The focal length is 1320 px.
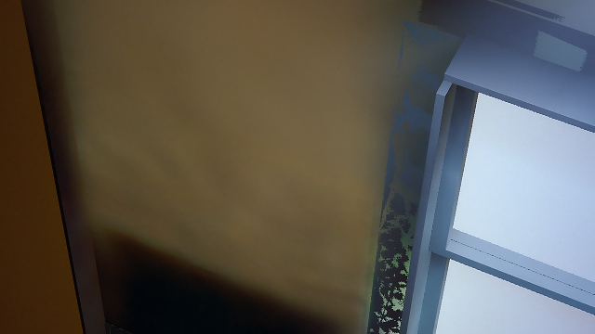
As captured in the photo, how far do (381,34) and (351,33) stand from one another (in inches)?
2.96

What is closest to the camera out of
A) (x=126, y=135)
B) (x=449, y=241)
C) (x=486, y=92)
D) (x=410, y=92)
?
(x=486, y=92)

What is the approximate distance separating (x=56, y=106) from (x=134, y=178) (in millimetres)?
334

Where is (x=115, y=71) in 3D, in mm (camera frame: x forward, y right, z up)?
(3429, -471, 247)

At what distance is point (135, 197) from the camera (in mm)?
3823

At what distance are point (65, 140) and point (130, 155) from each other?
187 millimetres

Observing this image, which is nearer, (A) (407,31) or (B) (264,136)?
(A) (407,31)

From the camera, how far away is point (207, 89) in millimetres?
3309

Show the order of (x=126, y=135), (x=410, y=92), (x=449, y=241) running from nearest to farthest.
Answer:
(x=410, y=92), (x=449, y=241), (x=126, y=135)

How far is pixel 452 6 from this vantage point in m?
2.741

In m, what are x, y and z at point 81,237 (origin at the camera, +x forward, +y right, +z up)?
(4.033, -0.659, -0.217)

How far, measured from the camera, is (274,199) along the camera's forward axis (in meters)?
3.522

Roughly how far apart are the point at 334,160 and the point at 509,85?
2.323ft

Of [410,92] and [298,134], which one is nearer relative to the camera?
[410,92]

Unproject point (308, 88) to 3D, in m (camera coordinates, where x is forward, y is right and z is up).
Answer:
(3.135, 0.025, 0.186)

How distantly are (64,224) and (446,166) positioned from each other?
1.577m

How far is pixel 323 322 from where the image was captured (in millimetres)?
3854

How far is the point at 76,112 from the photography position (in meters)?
3.645

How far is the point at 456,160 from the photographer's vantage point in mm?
2937

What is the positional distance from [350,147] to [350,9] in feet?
1.488

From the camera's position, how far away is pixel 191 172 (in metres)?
3.602

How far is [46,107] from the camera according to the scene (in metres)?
3.506

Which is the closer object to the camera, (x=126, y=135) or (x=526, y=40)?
(x=526, y=40)
